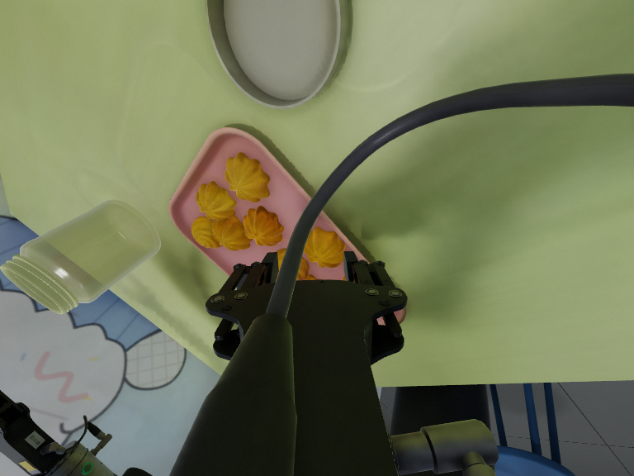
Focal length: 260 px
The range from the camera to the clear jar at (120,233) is 30 centimetres.
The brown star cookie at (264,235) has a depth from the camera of 24 centimetres.
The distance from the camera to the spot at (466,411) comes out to 34 centimetres.
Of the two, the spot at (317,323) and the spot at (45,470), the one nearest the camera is the spot at (317,323).
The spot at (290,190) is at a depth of 22 centimetres.
